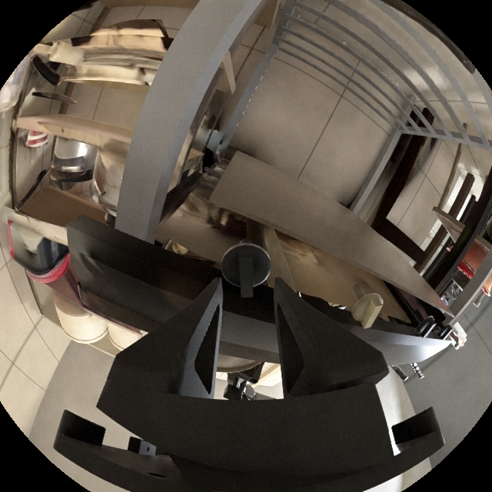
Distance from the fingertips to the spot at pixel <240, 395>: 439 mm.
Distance from the fingertips to the stove knob seen at <247, 266>: 12 mm.
Distance from the fingertips to the spot at pixel <255, 283>: 23 mm.
Distance from the fingertips to the spot at pixel <226, 365>: 275 mm.
